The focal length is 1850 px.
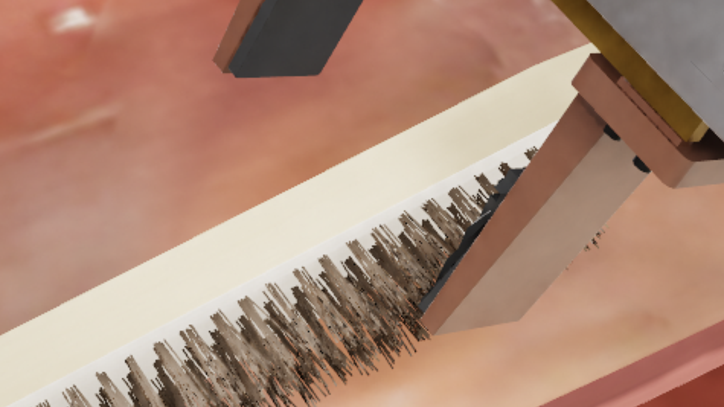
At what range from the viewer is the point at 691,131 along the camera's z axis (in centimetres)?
30.7

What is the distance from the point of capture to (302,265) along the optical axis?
1.248 ft

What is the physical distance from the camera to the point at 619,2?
0.309 m

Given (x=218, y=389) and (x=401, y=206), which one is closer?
(x=218, y=389)

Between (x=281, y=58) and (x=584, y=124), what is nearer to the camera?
(x=584, y=124)

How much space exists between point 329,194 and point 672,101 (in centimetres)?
9.8

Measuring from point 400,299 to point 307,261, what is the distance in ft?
0.070

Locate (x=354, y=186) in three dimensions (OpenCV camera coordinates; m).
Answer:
(-0.002, -0.003, 0.388)

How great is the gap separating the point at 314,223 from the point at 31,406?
70mm

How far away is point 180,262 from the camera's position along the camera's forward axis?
1.227 feet

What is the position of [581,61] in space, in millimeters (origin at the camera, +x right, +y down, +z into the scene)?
(48, -31, 413)

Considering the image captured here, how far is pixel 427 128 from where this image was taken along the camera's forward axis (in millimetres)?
398

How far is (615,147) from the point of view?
0.331 m

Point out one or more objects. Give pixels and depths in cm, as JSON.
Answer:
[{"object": "light wooden wire brush", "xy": [198, 314], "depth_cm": 37.0}]

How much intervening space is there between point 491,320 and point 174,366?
0.063 metres

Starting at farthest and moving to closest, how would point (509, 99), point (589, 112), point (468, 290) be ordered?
point (509, 99) > point (468, 290) > point (589, 112)

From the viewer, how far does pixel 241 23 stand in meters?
0.385

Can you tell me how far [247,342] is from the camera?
1.264 feet
